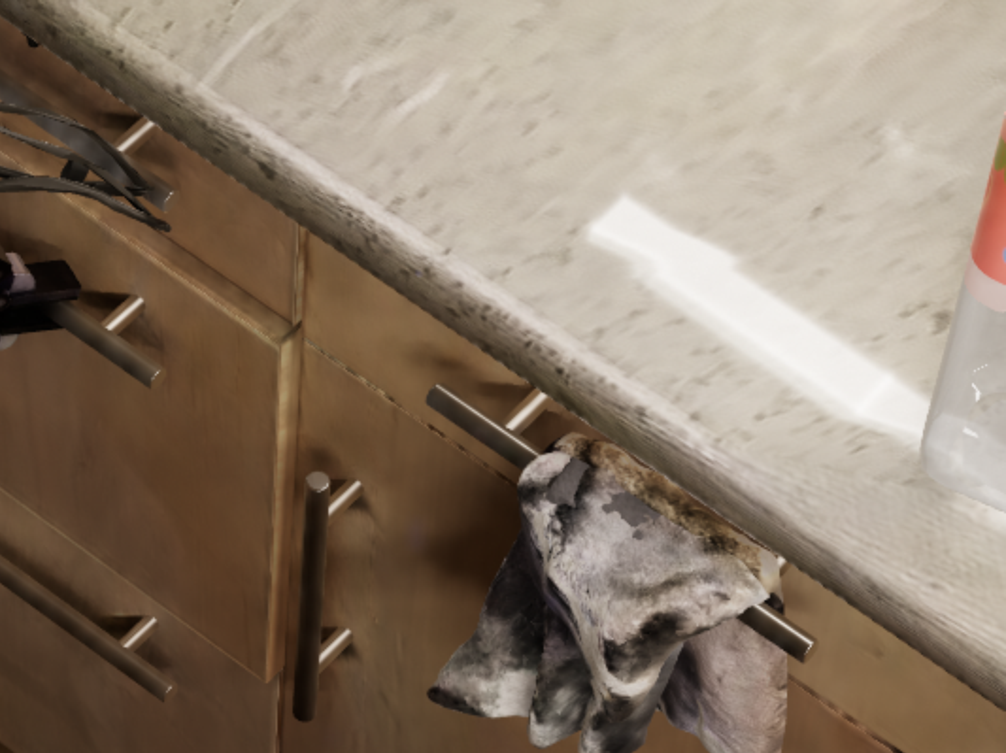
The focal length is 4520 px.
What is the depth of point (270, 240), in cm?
202.9
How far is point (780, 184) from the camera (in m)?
1.921
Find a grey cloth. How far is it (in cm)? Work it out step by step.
Pixel: (665, 631)
Edge pixels: (502, 564), (786, 687)
Apparent size = √((786 − 502)² + (687 − 564)²) = 309 px
Actual size ≈ 13.5 cm
Depth = focal length × actual size / apparent size = 4520 × 13.5 / 309 = 197.5 cm
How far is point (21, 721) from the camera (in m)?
2.569
